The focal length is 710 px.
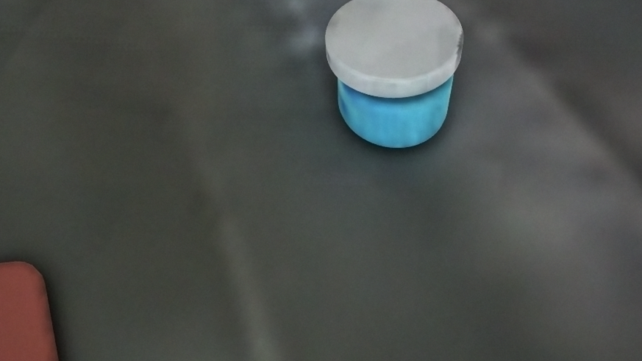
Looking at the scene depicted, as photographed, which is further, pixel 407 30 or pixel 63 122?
pixel 63 122

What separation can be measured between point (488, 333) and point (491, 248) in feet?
0.148

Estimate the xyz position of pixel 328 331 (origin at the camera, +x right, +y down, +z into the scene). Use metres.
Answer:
(0.004, 0.072, 0.339)

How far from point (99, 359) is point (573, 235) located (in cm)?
24.0

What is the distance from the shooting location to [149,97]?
1.414 ft

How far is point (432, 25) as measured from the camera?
0.371 meters

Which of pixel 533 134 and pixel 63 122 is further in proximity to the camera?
pixel 63 122

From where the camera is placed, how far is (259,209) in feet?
1.246

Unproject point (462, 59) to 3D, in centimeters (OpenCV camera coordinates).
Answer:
(8.4, -7.2, 42.5)

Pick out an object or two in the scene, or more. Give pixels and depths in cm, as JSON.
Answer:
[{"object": "jar", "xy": [372, 45], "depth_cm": 36.7}]

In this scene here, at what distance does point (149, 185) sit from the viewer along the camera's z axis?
395 mm

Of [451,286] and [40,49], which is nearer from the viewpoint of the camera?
[451,286]

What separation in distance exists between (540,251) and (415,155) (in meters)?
0.083

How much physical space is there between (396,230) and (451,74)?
0.085m

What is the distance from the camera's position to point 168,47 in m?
0.453

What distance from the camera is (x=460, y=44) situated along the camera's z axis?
1.192 feet

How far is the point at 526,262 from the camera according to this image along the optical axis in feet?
1.146

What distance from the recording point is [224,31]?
1.497 ft
